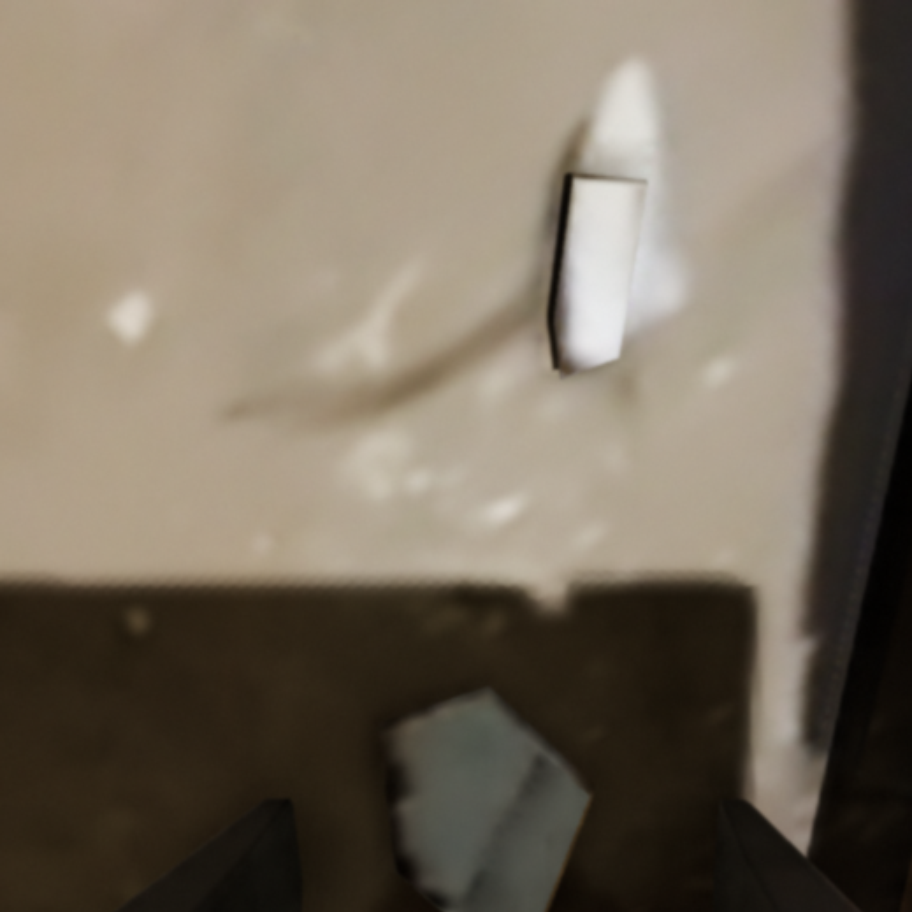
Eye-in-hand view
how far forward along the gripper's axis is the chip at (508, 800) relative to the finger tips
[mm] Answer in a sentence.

Depth-wise, along the approach, the chip at (508, 800) lies in front of the fingers by 7 millimetres.

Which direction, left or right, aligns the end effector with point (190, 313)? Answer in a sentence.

For alignment with point (190, 313), the direction of travel is left.

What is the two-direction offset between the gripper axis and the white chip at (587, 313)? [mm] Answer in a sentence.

Before approaching the white chip at (587, 313), the arm must first move 8 millimetres to the right and 58 millimetres up.

